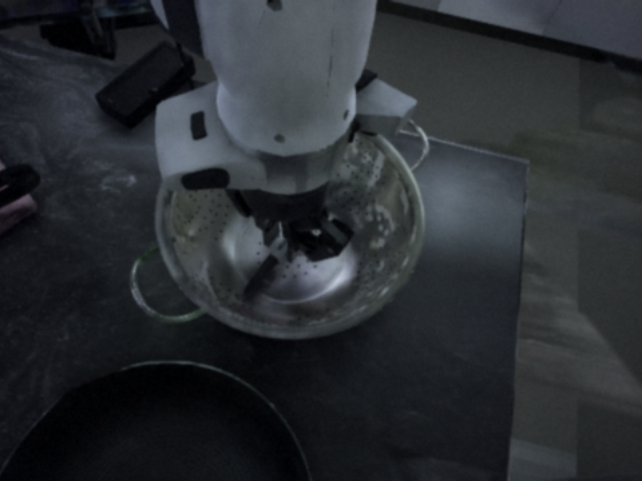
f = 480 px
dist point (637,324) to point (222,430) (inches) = 68
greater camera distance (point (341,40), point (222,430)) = point (222,430)
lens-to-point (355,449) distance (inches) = 18
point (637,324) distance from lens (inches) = 66
